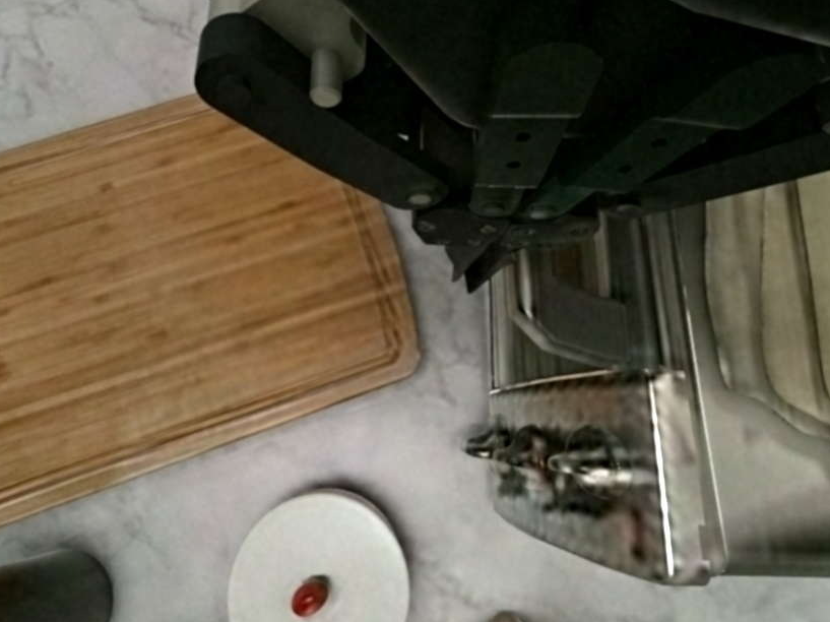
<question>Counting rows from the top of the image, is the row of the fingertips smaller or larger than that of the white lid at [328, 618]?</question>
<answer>The row number is smaller for the fingertips.</answer>
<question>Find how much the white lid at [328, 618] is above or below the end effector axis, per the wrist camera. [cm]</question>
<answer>Shift 17.8cm down to line up.</answer>
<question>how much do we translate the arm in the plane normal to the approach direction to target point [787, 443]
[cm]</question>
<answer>Move 12.9cm to the right and 7.0cm down.</answer>
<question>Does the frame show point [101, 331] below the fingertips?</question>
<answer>Yes.</answer>
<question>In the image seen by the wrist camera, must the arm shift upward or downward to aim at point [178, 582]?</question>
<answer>It's down.</answer>
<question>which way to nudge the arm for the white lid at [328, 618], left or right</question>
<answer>left</answer>
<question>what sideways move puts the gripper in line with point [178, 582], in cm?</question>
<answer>That's 17.0cm to the left.</answer>
